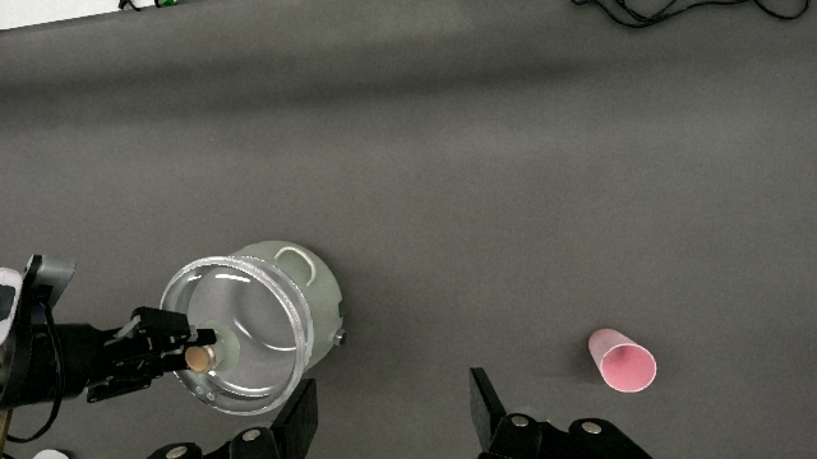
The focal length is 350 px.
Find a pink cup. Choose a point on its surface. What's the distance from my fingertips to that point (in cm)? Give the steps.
Where the fingertips would meet: at (393, 388), depth ≈ 15.4 cm
Pink cup: at (619, 362), depth ≈ 58.2 cm
Ahead = object depth - fingertip depth = 58.2 - 15.4 = 42.8 cm
Right of the fingertips ≈ 36.1 cm
Down from the fingertips ≈ 15.3 cm
Total distance = sqrt(ahead^2 + right^2 + down^2) = sqrt(42.8^2 + 36.1^2 + 15.3^2) = 58.0 cm
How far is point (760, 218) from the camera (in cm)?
54.3
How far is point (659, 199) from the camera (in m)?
0.564
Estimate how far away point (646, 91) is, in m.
0.550
